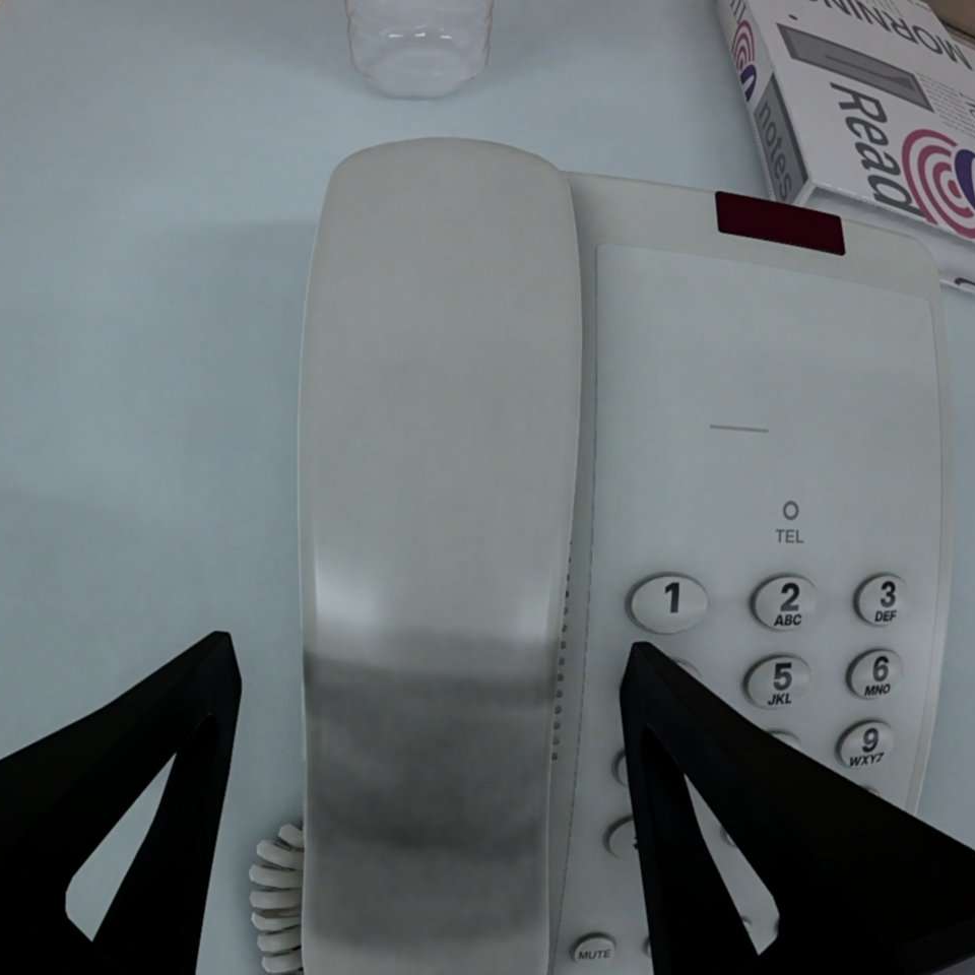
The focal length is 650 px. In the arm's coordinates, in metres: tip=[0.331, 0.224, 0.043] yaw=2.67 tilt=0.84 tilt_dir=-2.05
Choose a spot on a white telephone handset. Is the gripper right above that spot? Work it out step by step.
White telephone handset: pixel (417, 225)
Spot straight below the gripper: (430, 669)
Error right in the picture ≈ -0.005 m
Error up in the picture ≈ 0.074 m
Picture right, in the arm's axes = (cos(yaw), sin(yaw)) = (cos(2.67), sin(2.67)) = (-0.891, 0.454)
Picture up, in the arm's axes = (-sin(yaw), cos(yaw)) = (-0.454, -0.891)
Move = error right × picture right + error up × picture up = -0.005 × (-0.891, 0.454) + 0.074 × (-0.454, -0.891) = (-0.029, -0.068) m
Goal = tip + move = (0.331, 0.224) + (-0.029, -0.068) = (0.302, 0.156) m
Distance to move = √((-0.029)² + (-0.068)²) = 0.074 m
Lined up (within 0.02 m)? 0.074 ≥ 0.02, so no
